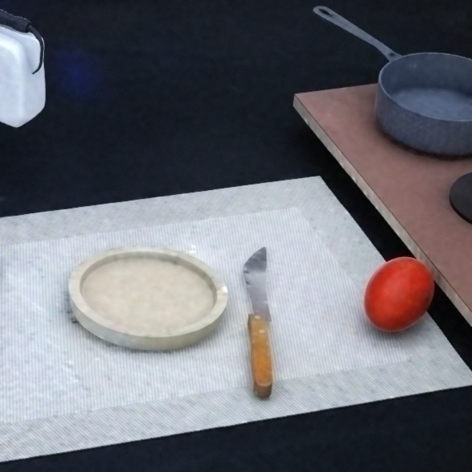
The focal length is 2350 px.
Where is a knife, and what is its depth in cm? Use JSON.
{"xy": [263, 368], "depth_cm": 181.6}
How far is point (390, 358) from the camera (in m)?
1.863
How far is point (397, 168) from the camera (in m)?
2.028
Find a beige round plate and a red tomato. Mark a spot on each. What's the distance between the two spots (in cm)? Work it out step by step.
Beige round plate: pixel (175, 286), depth ≈ 191.1 cm
Red tomato: pixel (400, 289), depth ≈ 186.2 cm
Difference across the image ≈ 17.6 cm
Depth difference = 191.1 − 186.2 = 4.9 cm
Straight-line distance = √(difference across the image² + depth difference²) = √(17.6² + 4.9²) = 18.3 cm
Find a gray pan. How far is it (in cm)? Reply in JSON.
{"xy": [442, 103], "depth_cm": 211.4}
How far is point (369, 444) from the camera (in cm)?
177.2
